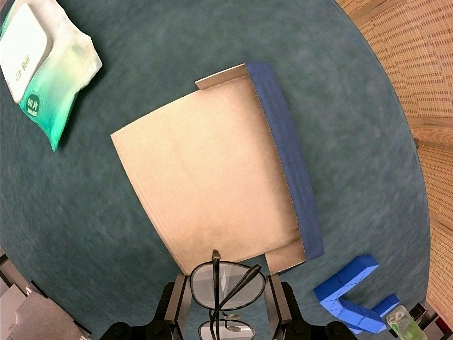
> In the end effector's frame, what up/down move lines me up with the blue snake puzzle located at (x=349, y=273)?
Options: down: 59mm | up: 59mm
down: 59mm
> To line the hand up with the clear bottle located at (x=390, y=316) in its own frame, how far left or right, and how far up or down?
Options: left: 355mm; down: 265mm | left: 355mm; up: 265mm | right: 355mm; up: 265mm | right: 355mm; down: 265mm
right: 355mm; down: 265mm
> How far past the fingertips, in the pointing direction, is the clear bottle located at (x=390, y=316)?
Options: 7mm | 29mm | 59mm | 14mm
59mm
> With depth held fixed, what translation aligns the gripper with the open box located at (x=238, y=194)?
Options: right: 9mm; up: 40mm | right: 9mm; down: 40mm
right: 9mm; up: 40mm
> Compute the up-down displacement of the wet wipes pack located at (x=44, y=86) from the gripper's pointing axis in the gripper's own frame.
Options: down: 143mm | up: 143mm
up: 143mm
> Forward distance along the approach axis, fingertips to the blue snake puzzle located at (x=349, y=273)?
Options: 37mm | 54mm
54mm
